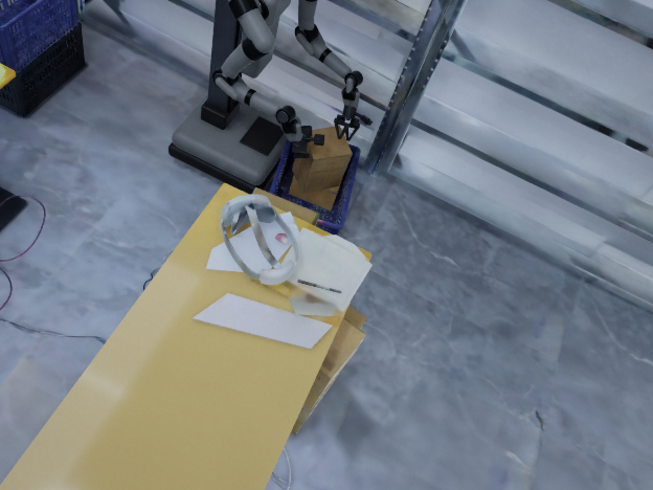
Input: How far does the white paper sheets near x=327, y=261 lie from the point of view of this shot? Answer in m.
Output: 1.97
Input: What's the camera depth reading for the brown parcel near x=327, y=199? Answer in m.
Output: 2.93
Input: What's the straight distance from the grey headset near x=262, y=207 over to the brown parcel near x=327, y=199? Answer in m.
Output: 1.03
